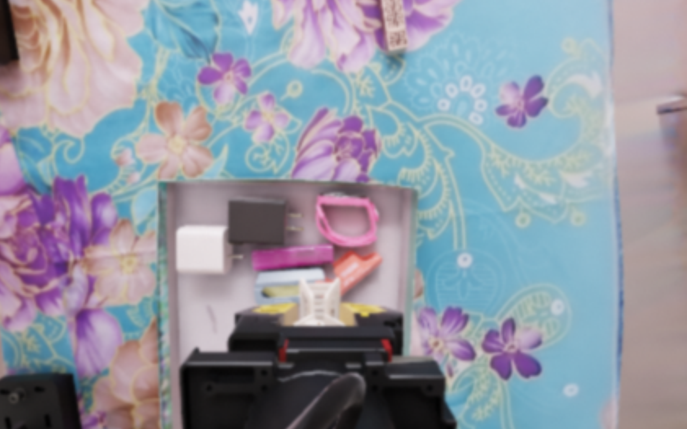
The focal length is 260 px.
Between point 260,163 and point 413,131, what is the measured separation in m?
0.15

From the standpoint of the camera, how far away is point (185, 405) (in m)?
0.09

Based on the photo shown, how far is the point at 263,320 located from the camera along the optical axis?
0.12 m

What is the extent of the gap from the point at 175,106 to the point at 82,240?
0.17m

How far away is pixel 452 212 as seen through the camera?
0.28 metres

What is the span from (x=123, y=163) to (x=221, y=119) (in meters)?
0.11

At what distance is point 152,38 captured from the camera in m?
0.22

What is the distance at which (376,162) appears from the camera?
0.27 meters

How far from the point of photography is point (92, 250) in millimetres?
239

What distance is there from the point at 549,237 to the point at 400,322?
23.1 centimetres

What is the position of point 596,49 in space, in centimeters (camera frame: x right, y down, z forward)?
(23.3, -15.6, 26.6)

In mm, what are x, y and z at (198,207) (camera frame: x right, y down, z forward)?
(-148, -7, 244)

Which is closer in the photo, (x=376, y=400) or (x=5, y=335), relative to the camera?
(x=376, y=400)

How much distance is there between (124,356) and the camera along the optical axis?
257mm

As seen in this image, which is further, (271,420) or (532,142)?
(532,142)

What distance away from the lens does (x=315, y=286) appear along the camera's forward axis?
7.98 inches

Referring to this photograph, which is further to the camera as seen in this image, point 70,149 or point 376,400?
point 70,149
